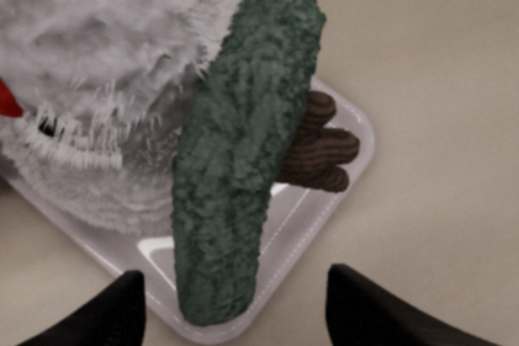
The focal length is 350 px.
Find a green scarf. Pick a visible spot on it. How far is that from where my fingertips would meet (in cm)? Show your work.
Where the fingertips would meet: at (235, 292), depth ≈ 12.1 cm
Green scarf: at (261, 112), depth ≈ 10.0 cm
Forward = object depth - fingertip depth = 10.0 - 12.1 = -2.1 cm
Right of the fingertips ≈ 0.7 cm
Down from the fingertips ≈ -5.8 cm
Straight-line distance = √(forward² + right² + down²) = √((-2.1)² + 0.7² + (-5.8)²) = 6.2 cm
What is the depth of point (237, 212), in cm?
11.6
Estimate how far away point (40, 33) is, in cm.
8.1
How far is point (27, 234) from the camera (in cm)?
24.1
